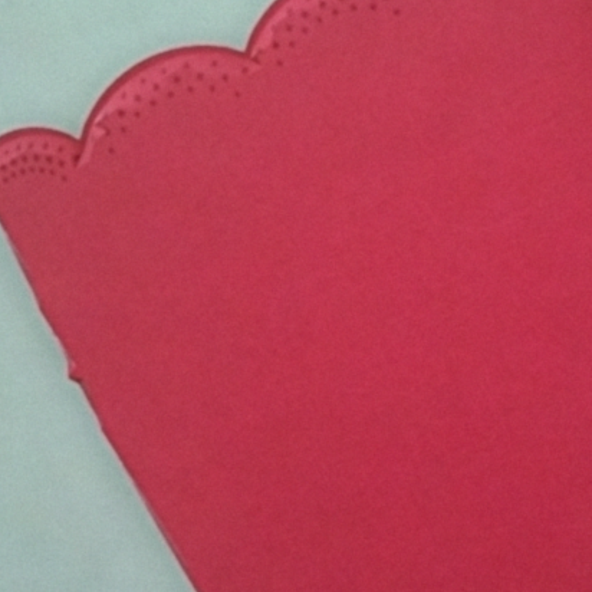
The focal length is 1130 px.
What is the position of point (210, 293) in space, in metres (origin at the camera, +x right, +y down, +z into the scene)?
(-0.017, -0.001, 0.227)

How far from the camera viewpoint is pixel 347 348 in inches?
8.87

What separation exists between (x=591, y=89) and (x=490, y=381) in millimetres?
60

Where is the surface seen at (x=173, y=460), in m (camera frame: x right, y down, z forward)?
(-0.025, 0.034, 0.237)

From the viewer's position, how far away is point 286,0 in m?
0.213

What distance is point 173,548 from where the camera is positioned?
24.5 centimetres

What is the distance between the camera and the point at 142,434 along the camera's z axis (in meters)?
0.237

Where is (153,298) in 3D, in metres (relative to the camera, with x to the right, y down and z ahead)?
(-0.029, 0.000, 0.229)

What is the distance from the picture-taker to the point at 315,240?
22.1 cm

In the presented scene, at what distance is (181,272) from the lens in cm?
22.7

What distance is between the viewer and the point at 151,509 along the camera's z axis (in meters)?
0.241

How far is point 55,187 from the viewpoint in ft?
0.744

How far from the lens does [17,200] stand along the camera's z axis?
0.750 feet
